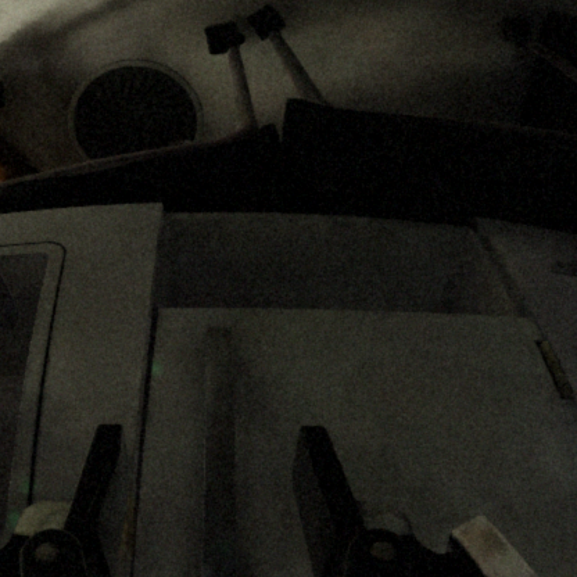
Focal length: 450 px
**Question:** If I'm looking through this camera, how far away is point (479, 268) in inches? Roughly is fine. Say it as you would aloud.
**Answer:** Thirteen inches

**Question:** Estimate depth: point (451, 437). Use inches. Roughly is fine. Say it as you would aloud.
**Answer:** Eight inches

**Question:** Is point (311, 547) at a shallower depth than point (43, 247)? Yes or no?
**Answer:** Yes

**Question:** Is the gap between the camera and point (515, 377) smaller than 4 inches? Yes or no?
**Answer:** No

